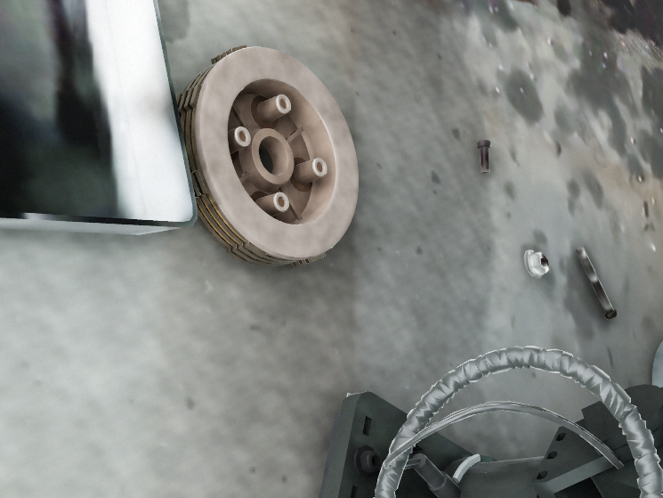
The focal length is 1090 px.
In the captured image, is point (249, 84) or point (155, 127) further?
point (249, 84)

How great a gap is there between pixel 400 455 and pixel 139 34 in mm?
222

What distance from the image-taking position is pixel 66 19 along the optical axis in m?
0.471

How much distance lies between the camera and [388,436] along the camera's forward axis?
1.744 feet

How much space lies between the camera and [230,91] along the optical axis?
1.657 ft

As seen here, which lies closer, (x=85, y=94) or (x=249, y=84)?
(x=85, y=94)

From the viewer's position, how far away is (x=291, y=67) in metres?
0.540

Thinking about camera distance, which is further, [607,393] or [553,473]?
[553,473]

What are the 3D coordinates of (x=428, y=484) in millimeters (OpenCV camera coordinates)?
(48, 116, 536)

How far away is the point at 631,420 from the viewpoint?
44.5 cm

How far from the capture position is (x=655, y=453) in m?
0.441

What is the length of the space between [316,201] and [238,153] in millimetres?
50

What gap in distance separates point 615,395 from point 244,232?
0.174 meters

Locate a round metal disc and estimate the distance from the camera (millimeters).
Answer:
(321, 191), 550 millimeters

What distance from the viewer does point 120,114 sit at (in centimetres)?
48.1

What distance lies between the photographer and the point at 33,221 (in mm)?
409

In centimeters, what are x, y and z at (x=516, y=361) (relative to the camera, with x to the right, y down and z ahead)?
(8.0, 4.9, 47.6)

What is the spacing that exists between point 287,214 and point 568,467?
0.581 feet
